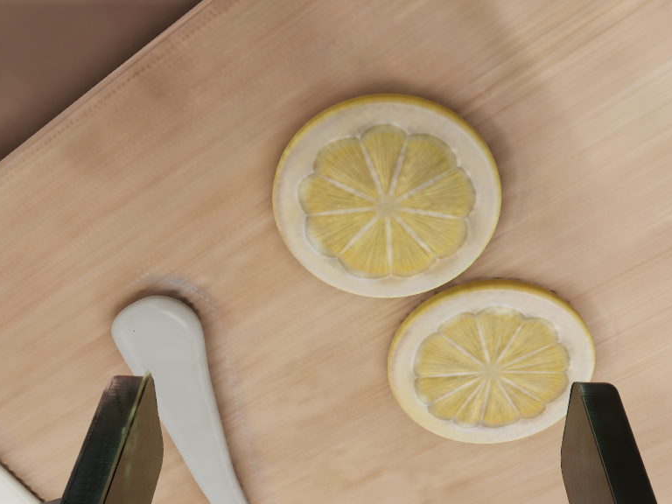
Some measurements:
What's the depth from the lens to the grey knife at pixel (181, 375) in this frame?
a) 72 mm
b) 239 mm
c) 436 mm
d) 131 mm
b
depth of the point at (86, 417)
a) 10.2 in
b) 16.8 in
a
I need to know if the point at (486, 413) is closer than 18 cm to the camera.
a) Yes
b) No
b
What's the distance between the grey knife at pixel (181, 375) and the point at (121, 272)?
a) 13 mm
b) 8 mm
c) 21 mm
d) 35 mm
d
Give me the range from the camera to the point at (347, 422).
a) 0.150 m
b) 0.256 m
b
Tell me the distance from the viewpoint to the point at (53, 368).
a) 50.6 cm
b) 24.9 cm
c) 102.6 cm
b
